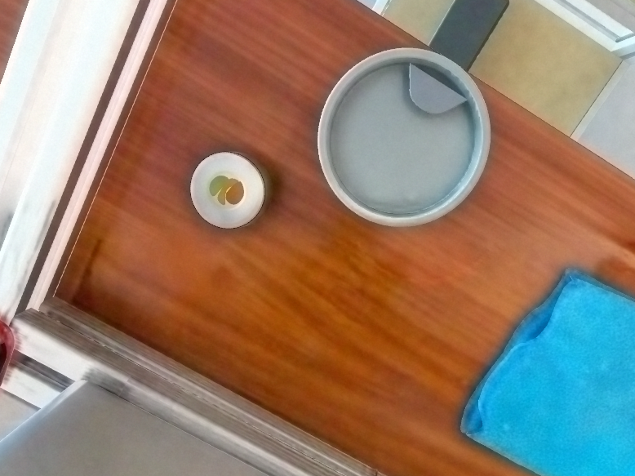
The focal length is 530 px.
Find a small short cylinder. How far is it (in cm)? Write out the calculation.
Position in the image: (245, 195)
Edges: (190, 190), (272, 190)
Apparent span = 272 - 190 = 82 px
True span ~ 3.8 cm
Distance = focal length * true span / apparent span = 530 * 3.8 / 82 = 24.6 cm
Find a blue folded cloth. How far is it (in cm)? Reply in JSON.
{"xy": [599, 357], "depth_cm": 27.2}
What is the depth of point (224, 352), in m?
0.290
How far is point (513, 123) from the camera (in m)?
0.250
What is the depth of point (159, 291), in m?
0.282
